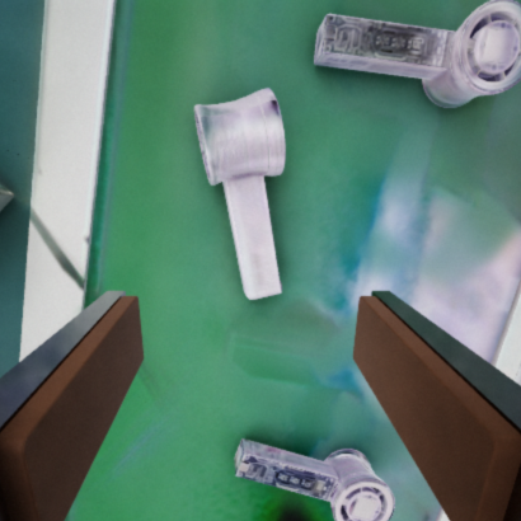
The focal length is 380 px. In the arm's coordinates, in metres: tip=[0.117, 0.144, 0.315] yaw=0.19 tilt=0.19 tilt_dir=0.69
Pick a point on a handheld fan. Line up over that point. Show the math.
Handheld fan: pixel (250, 128)
Going straight down, the gripper lands at: (192, 236)
Error right in the image ≈ 0.038 m
Error up in the image ≈ 0.074 m
Image right, in the arm's axes = (cos(yaw), sin(yaw)) = (cos(0.19), sin(0.19)) = (0.982, 0.189)
Image up, in the arm's axes = (-sin(yaw), cos(yaw)) = (-0.189, 0.982)
Move = error right × image right + error up × image up = 0.038 × (0.982, 0.189) + 0.074 × (-0.189, 0.982) = (0.023, 0.080) m
Goal = tip + move = (0.117, 0.144) + (0.023, 0.080) = (0.140, 0.224) m
Length of the move = √(0.023² + 0.080²) = 0.083 m
Lined up before moving (within 0.02 m)? 0.083 ≥ 0.02, so no
